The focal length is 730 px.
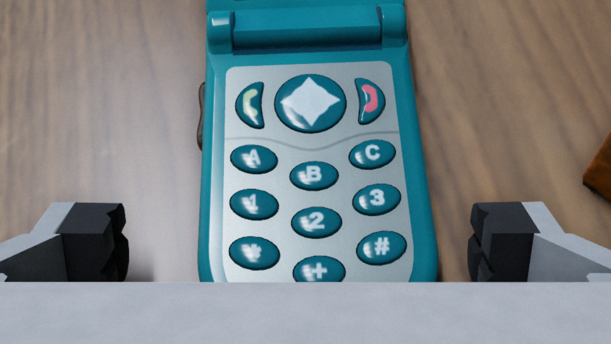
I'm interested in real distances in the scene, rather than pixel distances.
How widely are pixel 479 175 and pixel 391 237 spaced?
41mm

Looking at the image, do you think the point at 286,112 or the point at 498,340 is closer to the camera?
the point at 498,340

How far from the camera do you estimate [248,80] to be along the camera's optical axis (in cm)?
17.7

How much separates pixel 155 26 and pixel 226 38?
0.04 metres

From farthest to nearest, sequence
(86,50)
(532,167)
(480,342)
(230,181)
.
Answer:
(86,50), (532,167), (230,181), (480,342)

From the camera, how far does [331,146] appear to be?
168mm

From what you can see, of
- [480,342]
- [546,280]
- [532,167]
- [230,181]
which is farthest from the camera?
[532,167]

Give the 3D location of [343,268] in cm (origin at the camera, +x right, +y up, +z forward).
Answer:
(0.8, -2.0, 15.2)

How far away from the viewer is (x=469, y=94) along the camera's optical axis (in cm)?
19.7

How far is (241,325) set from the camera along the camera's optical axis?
0.10m

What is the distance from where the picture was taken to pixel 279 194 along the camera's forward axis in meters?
0.16

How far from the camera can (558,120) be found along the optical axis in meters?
0.19

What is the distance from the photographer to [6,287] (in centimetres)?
10.9

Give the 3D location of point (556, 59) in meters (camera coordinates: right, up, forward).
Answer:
(0.070, 0.031, 0.203)

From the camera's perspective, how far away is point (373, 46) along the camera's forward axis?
0.18 metres

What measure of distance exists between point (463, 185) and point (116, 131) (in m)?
0.09

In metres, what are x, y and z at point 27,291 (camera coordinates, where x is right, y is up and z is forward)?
(-0.041, -0.018, 0.107)

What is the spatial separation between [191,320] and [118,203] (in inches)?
2.43

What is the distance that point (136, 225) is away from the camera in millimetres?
179

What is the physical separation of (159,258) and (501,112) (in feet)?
0.32

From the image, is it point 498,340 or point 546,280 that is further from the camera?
point 546,280

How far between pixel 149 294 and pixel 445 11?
140 mm

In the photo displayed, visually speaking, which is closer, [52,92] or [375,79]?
[375,79]
